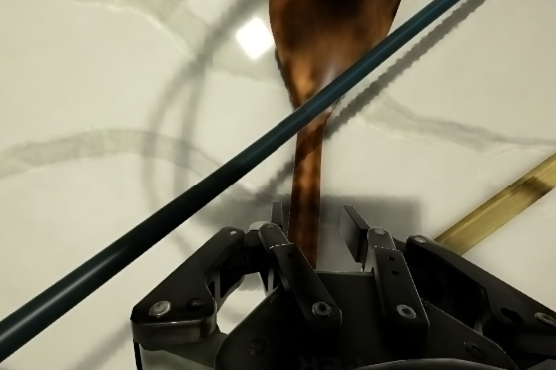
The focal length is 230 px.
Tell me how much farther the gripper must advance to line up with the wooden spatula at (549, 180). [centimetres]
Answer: Roughly 1.3 centimeters ahead of the tips.
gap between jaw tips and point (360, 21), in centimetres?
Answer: About 13.1 centimeters.
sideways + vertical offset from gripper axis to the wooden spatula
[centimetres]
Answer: Go 18.8 centimeters right and 2.1 centimeters up.
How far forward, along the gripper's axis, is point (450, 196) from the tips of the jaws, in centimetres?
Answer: Approximately 2.0 centimeters.
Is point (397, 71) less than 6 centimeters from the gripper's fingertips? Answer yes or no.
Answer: No
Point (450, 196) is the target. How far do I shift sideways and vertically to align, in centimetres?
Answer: Slide 11.7 centimeters right and 0.5 centimeters up.
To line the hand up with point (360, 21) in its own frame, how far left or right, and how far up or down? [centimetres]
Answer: It's 2.8 centimeters right and 12.8 centimeters up in the gripper's frame.
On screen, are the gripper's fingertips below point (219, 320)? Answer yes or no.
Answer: No.
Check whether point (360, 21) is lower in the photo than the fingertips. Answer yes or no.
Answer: No.
